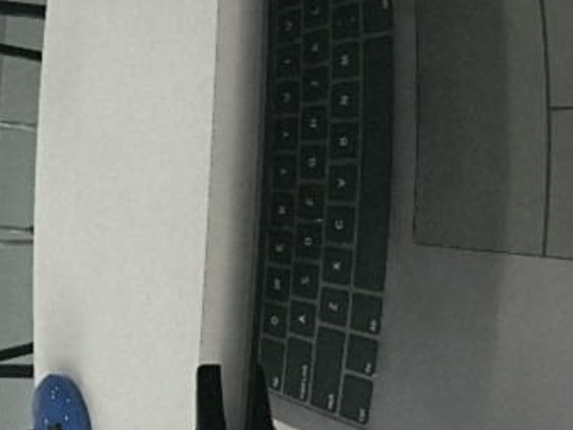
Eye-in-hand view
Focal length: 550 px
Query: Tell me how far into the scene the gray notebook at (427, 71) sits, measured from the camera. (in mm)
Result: 218 mm.
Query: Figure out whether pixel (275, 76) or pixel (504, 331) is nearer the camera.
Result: It's pixel (504, 331).
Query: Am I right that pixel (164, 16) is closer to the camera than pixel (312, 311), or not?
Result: no
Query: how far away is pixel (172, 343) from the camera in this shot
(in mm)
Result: Estimated at 360 mm.
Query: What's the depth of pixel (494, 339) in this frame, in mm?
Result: 196 mm from the camera.
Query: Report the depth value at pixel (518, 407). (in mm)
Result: About 187 mm.
